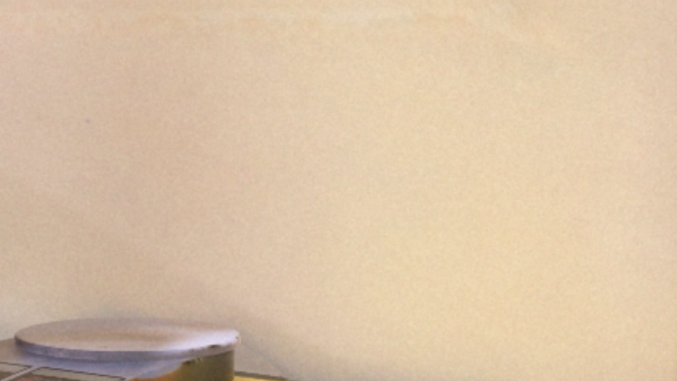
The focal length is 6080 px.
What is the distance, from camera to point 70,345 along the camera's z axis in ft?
13.00

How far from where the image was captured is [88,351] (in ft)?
12.93

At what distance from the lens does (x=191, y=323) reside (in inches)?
159.82

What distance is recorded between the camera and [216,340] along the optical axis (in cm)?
398.6
